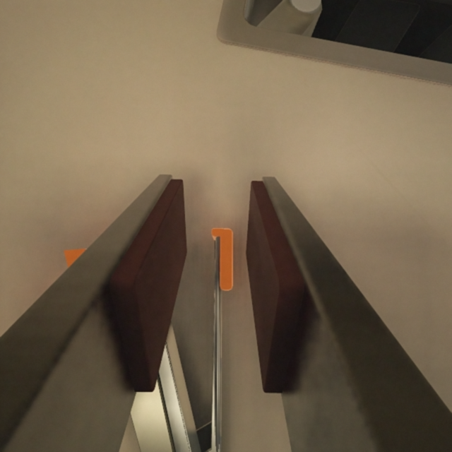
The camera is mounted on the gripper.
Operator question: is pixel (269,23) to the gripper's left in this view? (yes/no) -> No.
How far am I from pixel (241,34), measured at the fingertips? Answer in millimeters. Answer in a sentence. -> The straight-line distance between the gripper tips and pixel (241,34) is 82 mm.
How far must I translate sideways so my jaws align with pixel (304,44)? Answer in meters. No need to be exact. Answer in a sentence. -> Relative to the jaws, the side-to-side position of pixel (304,44) is 0.03 m to the right.
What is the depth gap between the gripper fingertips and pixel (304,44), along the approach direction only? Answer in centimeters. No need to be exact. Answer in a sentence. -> Pixel (304,44) lies ahead of the gripper tips, along the gripper axis, by 6 cm.
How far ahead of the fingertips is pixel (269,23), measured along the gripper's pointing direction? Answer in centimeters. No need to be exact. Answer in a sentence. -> Depth-wise, along the approach, pixel (269,23) lies in front of the fingers by 7 cm.
